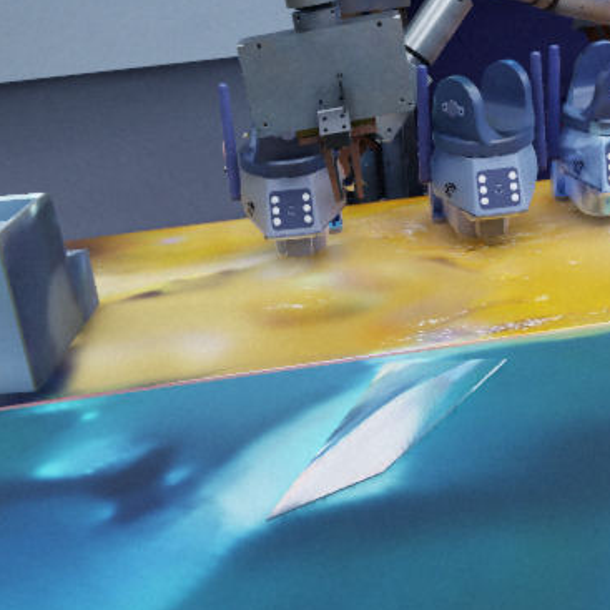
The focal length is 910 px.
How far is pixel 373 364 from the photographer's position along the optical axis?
765 mm

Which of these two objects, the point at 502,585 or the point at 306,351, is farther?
the point at 306,351

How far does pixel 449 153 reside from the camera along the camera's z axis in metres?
0.94

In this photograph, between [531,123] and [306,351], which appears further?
[531,123]

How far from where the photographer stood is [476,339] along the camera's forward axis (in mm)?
778

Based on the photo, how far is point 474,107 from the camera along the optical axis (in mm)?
892

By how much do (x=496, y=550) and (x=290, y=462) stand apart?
6.67 inches

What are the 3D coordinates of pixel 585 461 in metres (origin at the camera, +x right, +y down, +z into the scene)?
(0.188, 0.104, 0.602)

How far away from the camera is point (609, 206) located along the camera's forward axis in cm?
99.2

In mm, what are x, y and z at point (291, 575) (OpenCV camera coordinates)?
(-7, 157, 534)

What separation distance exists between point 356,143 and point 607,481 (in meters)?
0.39

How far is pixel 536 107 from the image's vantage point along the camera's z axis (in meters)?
0.95

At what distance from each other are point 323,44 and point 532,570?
48.0 cm

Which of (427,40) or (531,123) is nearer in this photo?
(531,123)

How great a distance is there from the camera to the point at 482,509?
1.865ft

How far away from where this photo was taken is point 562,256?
929 millimetres

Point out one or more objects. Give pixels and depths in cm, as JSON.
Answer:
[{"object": "teal conveyor belt", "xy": [103, 555], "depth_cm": 57.4}, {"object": "white sheet", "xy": [353, 447], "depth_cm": 63.3}]

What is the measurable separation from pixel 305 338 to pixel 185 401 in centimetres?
13.2
